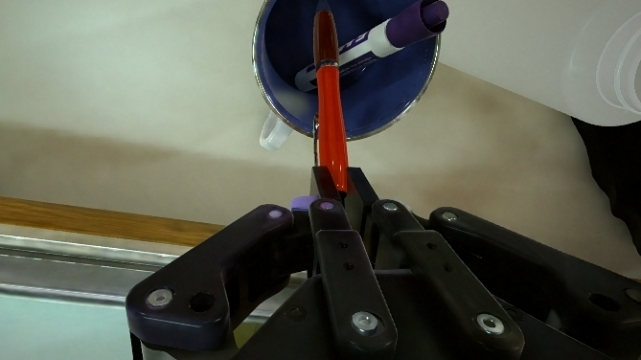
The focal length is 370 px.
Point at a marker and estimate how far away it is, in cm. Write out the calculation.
Location: (355, 50)
Endpoints: (360, 36), (372, 62)
Span in the image = √((372 - 360)² + (62 - 36)²) = 29 px
True span ≈ 1.6 cm
Depth = focal length · true span / span in the image = 370 · 1.6 / 29 = 20.4 cm
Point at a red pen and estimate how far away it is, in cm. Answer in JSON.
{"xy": [324, 59], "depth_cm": 19.4}
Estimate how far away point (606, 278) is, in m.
0.10
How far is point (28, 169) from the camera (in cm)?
30.6
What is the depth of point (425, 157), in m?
0.32
